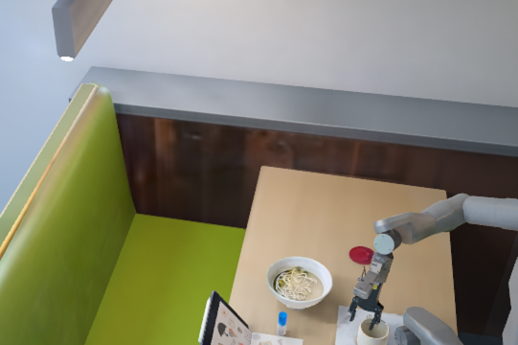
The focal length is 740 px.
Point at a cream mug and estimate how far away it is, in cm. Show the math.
Position in the image: (367, 342)
Edge pixels: (358, 331), (387, 339)
Size in the image = √((387 − 358)² + (339 − 331)²) = 30 px
True size ≈ 8.6 cm
Distance from the camera = focal length × true size / size in the image = 740 × 8.6 / 30 = 212.1 cm
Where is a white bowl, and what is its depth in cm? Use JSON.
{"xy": [290, 277], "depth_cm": 235.0}
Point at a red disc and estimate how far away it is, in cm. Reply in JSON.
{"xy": [363, 257], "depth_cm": 252.7}
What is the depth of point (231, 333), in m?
2.163
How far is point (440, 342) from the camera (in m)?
1.650
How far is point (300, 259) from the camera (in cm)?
237.9
